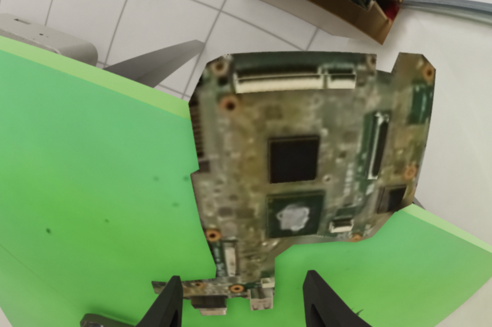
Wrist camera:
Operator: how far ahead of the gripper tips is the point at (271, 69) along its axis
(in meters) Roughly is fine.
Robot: ~0.01 m
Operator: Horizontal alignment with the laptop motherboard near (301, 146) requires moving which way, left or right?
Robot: Right
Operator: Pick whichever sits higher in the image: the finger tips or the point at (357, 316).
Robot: The finger tips
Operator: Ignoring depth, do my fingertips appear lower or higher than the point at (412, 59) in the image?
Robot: Lower
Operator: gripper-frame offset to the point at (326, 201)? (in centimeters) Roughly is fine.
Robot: Right: 3 cm, up: 4 cm, forward: 1 cm
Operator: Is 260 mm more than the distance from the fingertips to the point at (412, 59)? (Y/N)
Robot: Y
